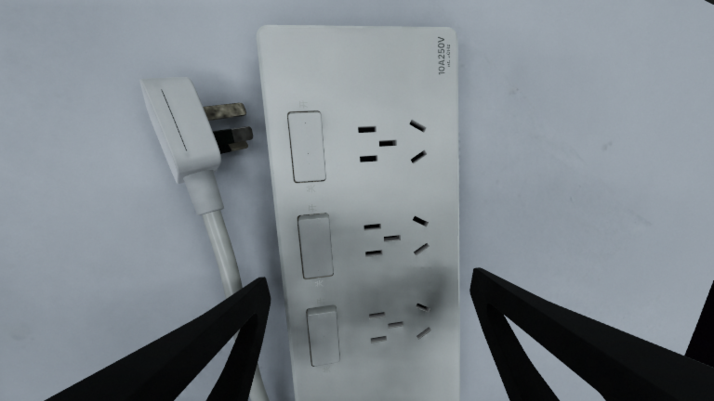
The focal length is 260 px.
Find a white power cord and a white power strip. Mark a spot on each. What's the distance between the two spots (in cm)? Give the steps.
White power cord: at (181, 116), depth ≈ 9.6 cm
White power strip: at (372, 255), depth ≈ 12.4 cm
Gap across the image ≈ 9.2 cm
Depth gap = 12.4 − 9.6 = 2.8 cm
Straight-line distance = √(gap across the image² + depth gap²) = √(9.2² + 2.8²) = 9.6 cm
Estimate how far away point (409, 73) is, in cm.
11.4
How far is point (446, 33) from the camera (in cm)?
11.4
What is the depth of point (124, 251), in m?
0.132
